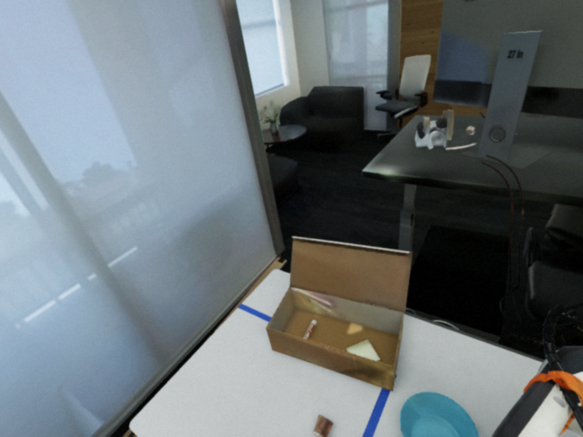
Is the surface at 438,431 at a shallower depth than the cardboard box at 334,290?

Yep

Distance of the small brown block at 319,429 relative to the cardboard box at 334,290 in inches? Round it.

approx 16 inches

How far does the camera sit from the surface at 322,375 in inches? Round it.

Depth: 37 inches.

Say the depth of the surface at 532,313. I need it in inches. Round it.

50 inches.

